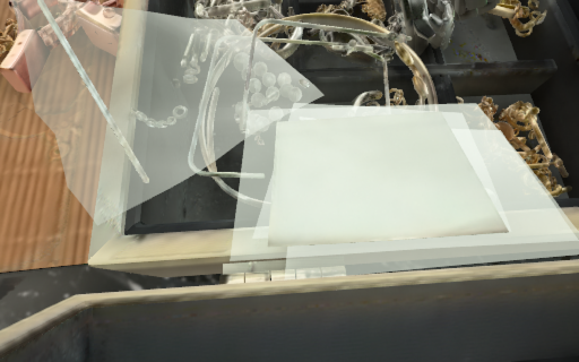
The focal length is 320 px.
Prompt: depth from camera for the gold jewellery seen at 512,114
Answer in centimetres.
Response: 10.8

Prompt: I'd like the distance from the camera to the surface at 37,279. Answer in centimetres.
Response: 9.9

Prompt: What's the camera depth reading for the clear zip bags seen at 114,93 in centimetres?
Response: 6.5

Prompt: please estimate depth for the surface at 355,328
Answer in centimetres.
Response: 5.1

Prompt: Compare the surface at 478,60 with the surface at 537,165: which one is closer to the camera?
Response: surface at 537,165

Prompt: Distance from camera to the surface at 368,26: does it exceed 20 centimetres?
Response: nope

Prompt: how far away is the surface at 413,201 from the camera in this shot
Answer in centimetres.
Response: 6.0

